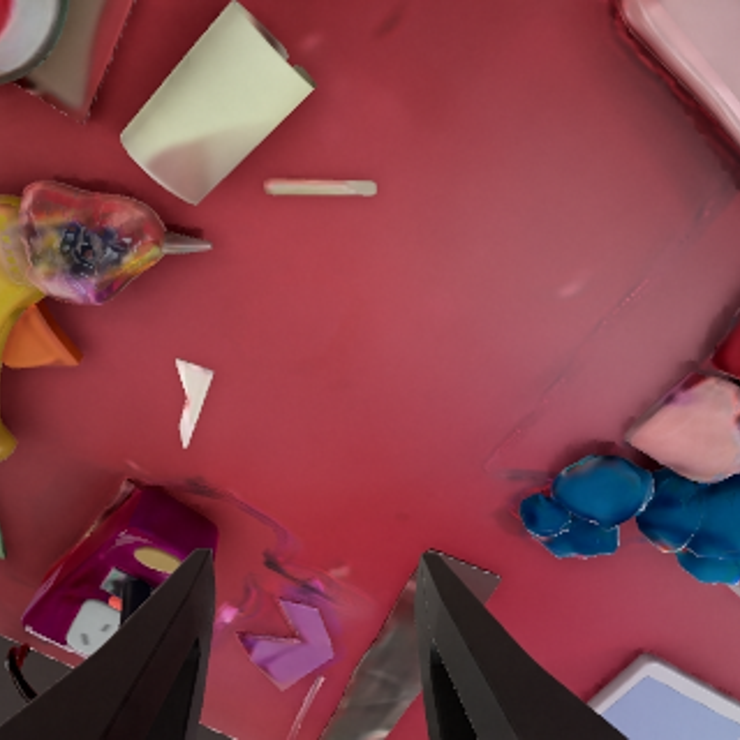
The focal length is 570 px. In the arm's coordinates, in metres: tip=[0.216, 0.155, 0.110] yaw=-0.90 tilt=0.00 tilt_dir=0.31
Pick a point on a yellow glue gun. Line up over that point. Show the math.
Yellow glue gun: pixel (72, 241)
Spot straight below the gripper: (319, 308)
Offset right in the image ≈ -0.092 m
Offset up in the image ≈ 0.031 m
Image right, in the arm's axes = (cos(yaw), sin(yaw)) = (cos(-0.90), sin(-0.90)) = (0.622, -0.783)
Image up, in the arm's axes = (-sin(yaw), cos(yaw)) = (0.783, 0.622)
Move = offset right · image right + offset up · image up = -0.092 · (0.622, -0.783) + 0.031 · (0.783, 0.622) = (-0.033, 0.091) m
Goal = tip + move = (0.216, 0.155) + (-0.033, 0.091) = (0.183, 0.246) m
Length of the move = √((-0.033)² + 0.091²) = 0.097 m
Lined up to begin with (within 0.02 m)? 0.097 ≥ 0.02, so no
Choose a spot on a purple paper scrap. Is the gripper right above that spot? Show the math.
Purple paper scrap: pixel (278, 660)
Spot straight below the gripper: (319, 308)
Offset right in the image ≈ -0.020 m
Offset up in the image ≈ -0.218 m
Image right, in the arm's axes = (cos(yaw), sin(yaw)) = (cos(-0.90), sin(-0.90)) = (0.622, -0.783)
Image up, in the arm's axes = (-sin(yaw), cos(yaw)) = (0.783, 0.622)
Move = offset right · image right + offset up · image up = -0.020 · (0.622, -0.783) + (-0.218) · (0.783, 0.622) = (-0.183, -0.120) m
Goal = tip + move = (0.216, 0.155) + (-0.183, -0.120) = (0.033, 0.035) m
Length of the move = √((-0.183)² + (-0.120)²) = 0.219 m
Lined up (within 0.02 m)? 0.219 ≥ 0.02, so no
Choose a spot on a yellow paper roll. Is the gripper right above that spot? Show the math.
Yellow paper roll: pixel (197, 107)
Spot straight below the gripper: (319, 308)
Offset right in the image ≈ -0.038 m
Offset up in the image ≈ 0.077 m
Image right, in the arm's axes = (cos(yaw), sin(yaw)) = (cos(-0.90), sin(-0.90)) = (0.622, -0.783)
Image up, in the arm's axes = (-sin(yaw), cos(yaw)) = (0.783, 0.622)
Move = offset right · image right + offset up · image up = -0.038 · (0.622, -0.783) + 0.077 · (0.783, 0.622) = (0.037, 0.078) m
Goal = tip + move = (0.216, 0.155) + (0.037, 0.078) = (0.253, 0.233) m
Length of the move = √(0.037² + 0.078²) = 0.086 m
Lined up (within 0.02 m)? 0.086 ≥ 0.02, so no
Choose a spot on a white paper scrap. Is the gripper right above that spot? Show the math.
White paper scrap: pixel (193, 408)
Spot straight below the gripper: (319, 308)
Offset right in the image ≈ -0.057 m
Offset up in the image ≈ -0.049 m
Image right, in the arm's axes = (cos(yaw), sin(yaw)) = (cos(-0.90), sin(-0.90)) = (0.622, -0.783)
Image up, in the arm's axes = (-sin(yaw), cos(yaw)) = (0.783, 0.622)
Move = offset right · image right + offset up · image up = -0.057 · (0.622, -0.783) + (-0.049) · (0.783, 0.622) = (-0.074, 0.014) m
Goal = tip + move = (0.216, 0.155) + (-0.074, 0.014) = (0.142, 0.169) m
Length of the move = √((-0.074)² + 0.014²) = 0.075 m
Lined up (within 0.02 m)? 0.075 ≥ 0.02, so no
